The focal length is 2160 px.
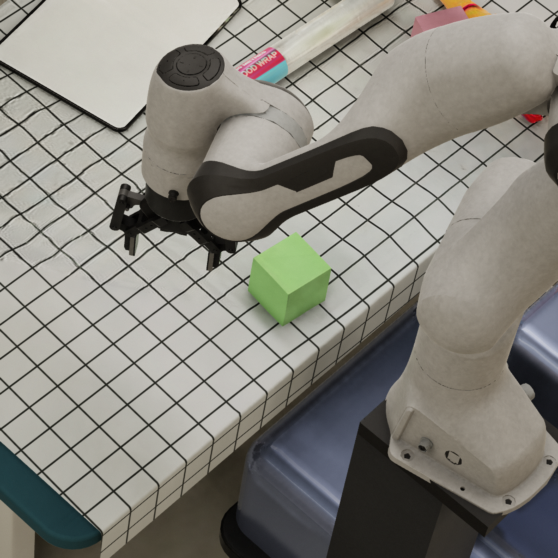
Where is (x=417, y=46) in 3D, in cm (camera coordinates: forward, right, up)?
(213.2, 13.6, 23.0)

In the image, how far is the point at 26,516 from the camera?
2.55 m

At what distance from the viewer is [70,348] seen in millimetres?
2686

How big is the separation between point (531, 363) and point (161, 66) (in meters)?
0.72

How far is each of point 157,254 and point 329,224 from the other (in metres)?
0.23

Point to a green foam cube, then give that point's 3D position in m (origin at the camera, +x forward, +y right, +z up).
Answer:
(283, 266), at (2.707, 0.005, 0.015)

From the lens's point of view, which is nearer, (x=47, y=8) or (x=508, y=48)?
(x=508, y=48)

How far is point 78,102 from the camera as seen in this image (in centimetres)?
291.7

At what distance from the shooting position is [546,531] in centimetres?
289.8

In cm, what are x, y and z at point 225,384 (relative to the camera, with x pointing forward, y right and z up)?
(267.8, -6.6, -13.1)

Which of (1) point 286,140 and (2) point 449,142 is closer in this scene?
(1) point 286,140

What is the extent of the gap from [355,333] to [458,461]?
0.28 meters

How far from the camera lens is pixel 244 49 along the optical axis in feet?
9.88

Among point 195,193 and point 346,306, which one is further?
point 346,306

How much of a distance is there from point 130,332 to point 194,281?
4.53 inches

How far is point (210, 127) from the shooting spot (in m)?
2.29

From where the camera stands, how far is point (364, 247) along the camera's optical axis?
282.2 centimetres

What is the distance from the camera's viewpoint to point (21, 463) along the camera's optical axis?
258.7 cm
